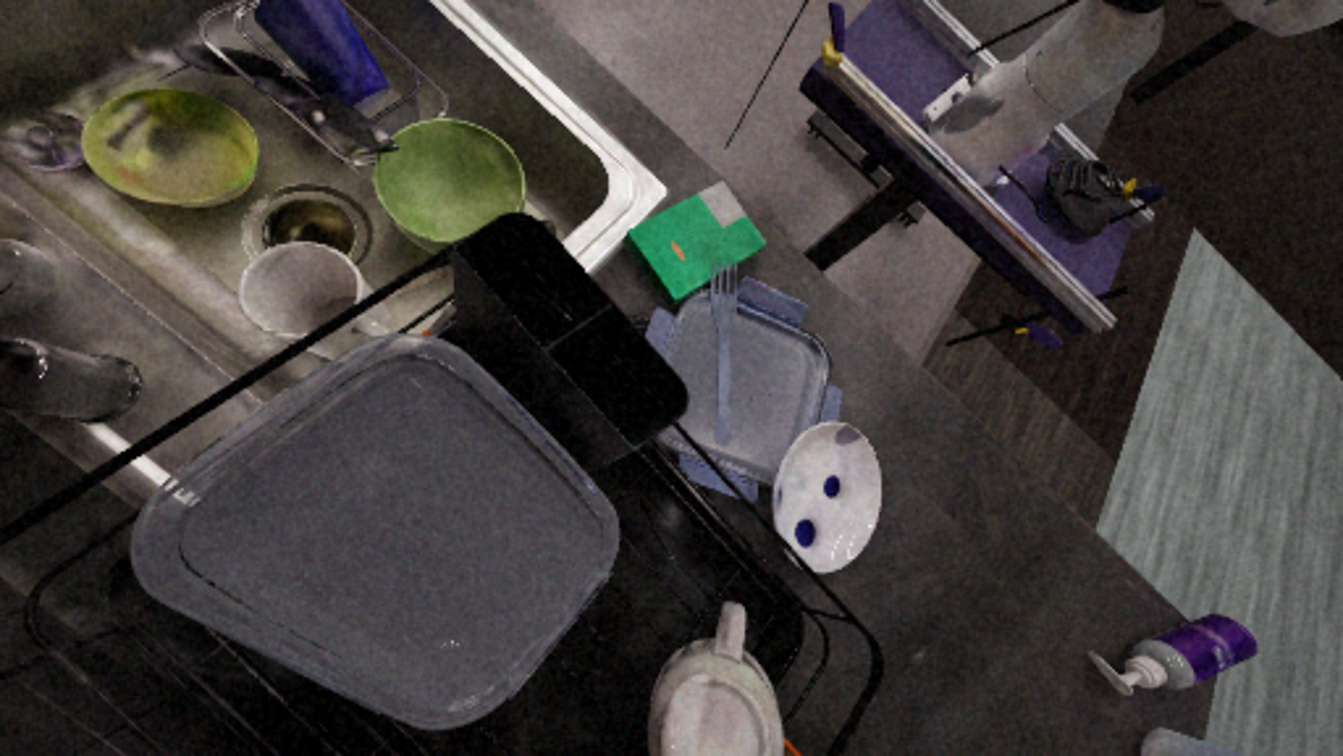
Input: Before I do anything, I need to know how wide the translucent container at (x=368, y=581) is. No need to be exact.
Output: 8 in
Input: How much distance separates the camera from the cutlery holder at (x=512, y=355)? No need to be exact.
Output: 11 in
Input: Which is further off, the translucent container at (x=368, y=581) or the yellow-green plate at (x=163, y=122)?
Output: the yellow-green plate
